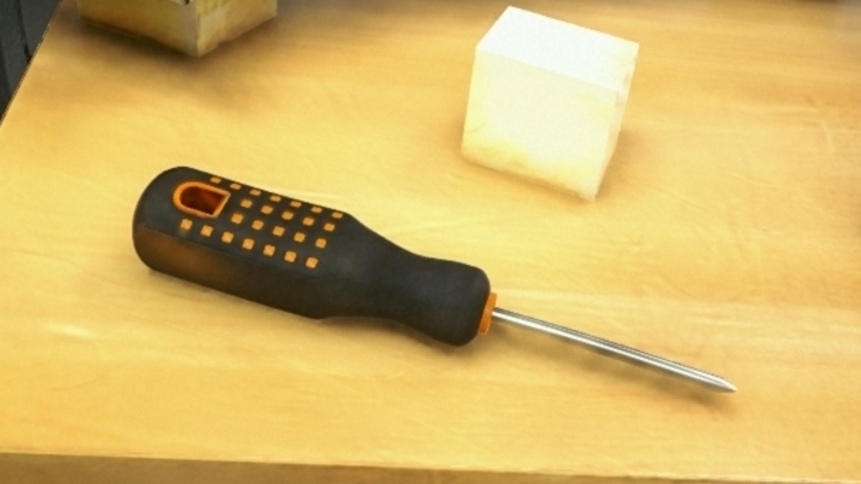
- the white block width estimate: 5.6 centimeters
